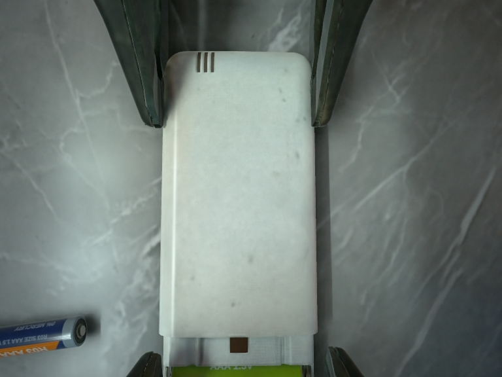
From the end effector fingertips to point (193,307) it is 2.4 centimetres.
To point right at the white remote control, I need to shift 1.1 centimetres left and 2.8 centimetres up.
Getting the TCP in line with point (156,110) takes 2.8 centimetres left and 6.5 centimetres up.
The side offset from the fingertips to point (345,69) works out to 3.0 centimetres right.
